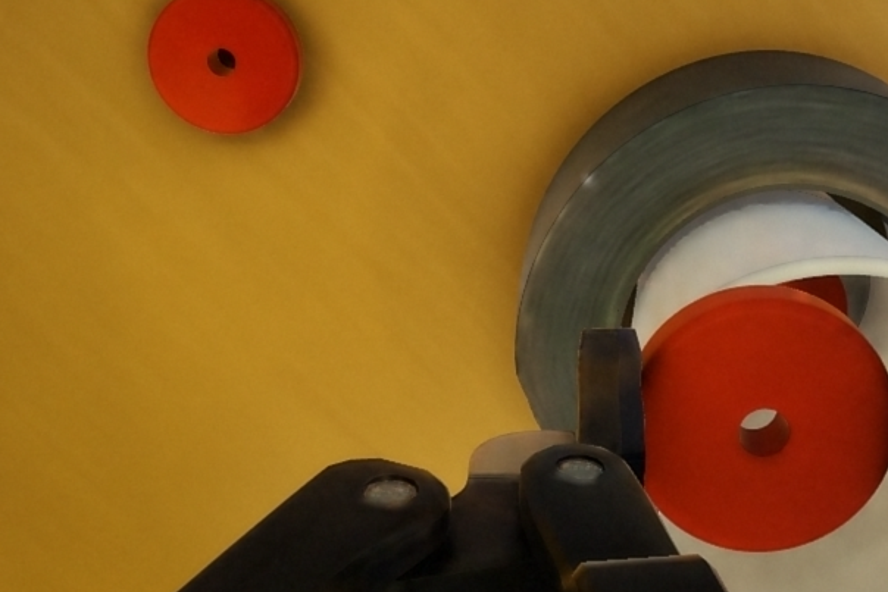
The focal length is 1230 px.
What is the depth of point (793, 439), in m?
0.166
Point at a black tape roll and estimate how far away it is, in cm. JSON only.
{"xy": [846, 140], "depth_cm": 27.1}
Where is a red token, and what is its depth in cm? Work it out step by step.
Pixel: (697, 428)
Endpoints: (769, 285), (769, 552)
Size in the image = 552 - 285 = 267 px
Actual size: about 3.7 cm
Distance = focal length * actual size / size in the image = 1230 * 3.7 / 267 = 17.0 cm
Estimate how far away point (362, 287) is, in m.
0.331
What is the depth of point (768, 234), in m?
0.249
